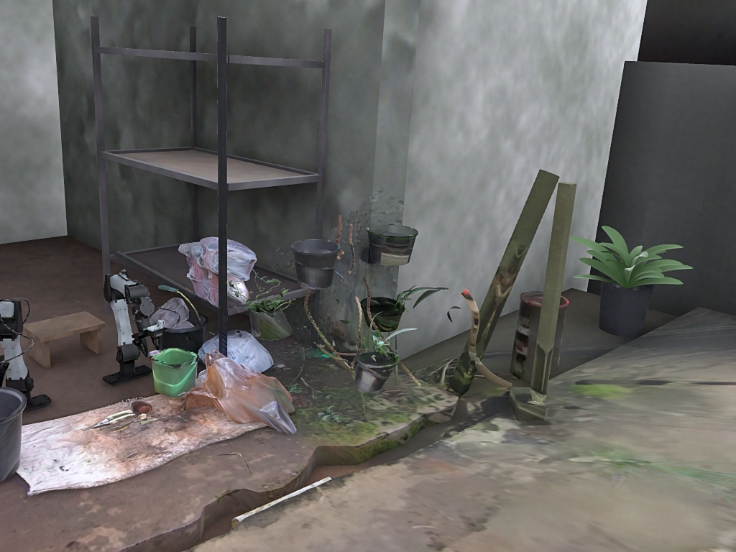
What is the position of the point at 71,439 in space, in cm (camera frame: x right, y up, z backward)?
(-107.3, -59.2, -250.1)

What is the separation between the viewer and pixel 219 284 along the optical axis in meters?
2.93

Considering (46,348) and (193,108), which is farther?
(193,108)

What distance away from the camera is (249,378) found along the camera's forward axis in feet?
9.02

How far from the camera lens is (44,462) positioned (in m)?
2.35

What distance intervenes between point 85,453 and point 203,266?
3.094 feet

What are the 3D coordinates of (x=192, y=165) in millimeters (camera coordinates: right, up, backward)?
(-840, 527, -3305)

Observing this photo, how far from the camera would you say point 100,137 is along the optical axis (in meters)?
3.44

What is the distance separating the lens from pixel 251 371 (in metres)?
2.79

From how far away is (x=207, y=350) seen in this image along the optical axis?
308.0 centimetres

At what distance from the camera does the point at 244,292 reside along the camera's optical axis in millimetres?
3013

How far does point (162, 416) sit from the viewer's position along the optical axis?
8.857 feet

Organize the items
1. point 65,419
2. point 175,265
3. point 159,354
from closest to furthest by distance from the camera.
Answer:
point 65,419 → point 159,354 → point 175,265

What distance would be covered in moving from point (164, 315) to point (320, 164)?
3.222ft

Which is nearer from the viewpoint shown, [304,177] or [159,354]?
[159,354]

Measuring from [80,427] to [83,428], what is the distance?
1.4 centimetres

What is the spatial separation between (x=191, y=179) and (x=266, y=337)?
745 mm

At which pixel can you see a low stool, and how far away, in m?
(84,325), 3.137 m
